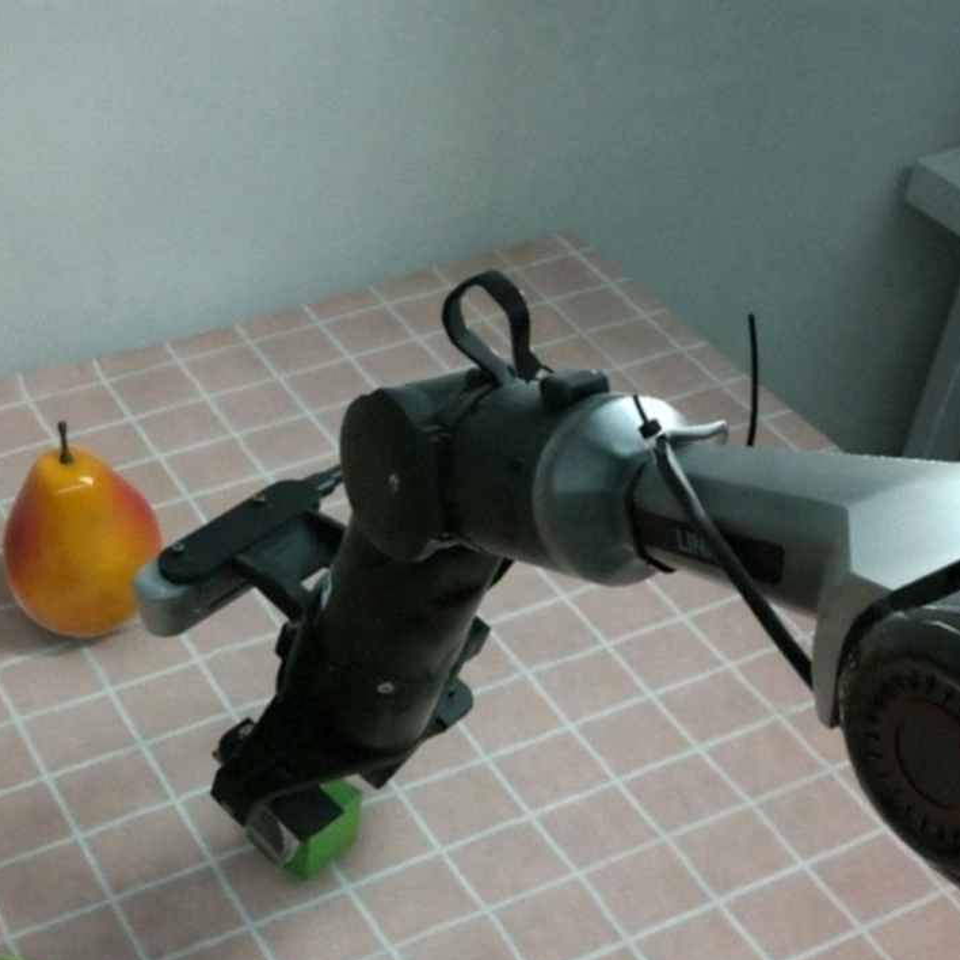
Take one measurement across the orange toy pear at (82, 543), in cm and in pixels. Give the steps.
Actual size ≈ 8.4 cm
Endpoints: (42, 625), (118, 473)
Size in the image = √((118 - 42)² + (625 - 473)²) = 170 px
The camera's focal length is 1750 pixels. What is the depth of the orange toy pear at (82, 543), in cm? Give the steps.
Depth = focal length × actual size / size in the image = 1750 × 8.4 / 170 = 86.5 cm
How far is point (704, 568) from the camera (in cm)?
46.3
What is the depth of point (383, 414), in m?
0.567
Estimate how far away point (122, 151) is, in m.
0.969
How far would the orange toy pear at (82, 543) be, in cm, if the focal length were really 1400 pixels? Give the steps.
Depth = focal length × actual size / size in the image = 1400 × 8.4 / 170 = 69.2 cm
